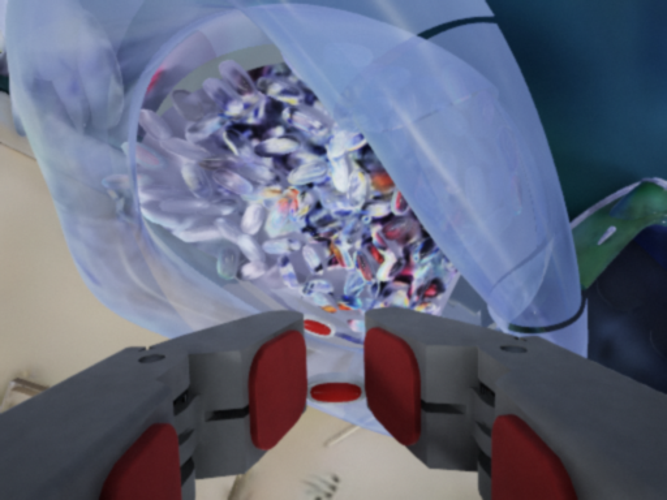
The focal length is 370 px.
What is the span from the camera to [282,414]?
111 millimetres

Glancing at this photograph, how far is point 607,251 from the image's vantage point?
19.9 cm

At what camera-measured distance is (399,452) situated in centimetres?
24.8

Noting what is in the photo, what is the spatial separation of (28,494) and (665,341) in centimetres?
30.0

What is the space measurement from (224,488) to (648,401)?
0.815 ft

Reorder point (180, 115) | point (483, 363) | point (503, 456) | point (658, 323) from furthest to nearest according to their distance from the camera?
point (658, 323), point (180, 115), point (483, 363), point (503, 456)

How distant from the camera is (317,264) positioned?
0.240 m

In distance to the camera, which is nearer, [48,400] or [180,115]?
[48,400]

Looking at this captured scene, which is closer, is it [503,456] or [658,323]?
[503,456]

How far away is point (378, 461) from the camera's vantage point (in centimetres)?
24.9

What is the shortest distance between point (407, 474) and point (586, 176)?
241 mm

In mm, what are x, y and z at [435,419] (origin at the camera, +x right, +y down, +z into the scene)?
(27, 45, 97)

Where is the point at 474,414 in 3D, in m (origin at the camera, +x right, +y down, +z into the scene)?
(0.036, 0.042, 0.093)

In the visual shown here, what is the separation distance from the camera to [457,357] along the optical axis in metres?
0.095

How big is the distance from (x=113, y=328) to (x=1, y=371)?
0.082 meters

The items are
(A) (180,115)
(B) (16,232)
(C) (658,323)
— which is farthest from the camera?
(B) (16,232)

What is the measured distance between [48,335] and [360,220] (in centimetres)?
22.4

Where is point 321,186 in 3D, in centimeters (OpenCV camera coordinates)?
(-0.8, -4.0, 23.0)

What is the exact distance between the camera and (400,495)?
9.80 inches

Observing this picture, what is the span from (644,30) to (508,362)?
0.306 meters

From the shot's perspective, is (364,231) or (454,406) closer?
(454,406)

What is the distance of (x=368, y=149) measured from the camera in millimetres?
215

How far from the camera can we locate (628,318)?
0.727 feet
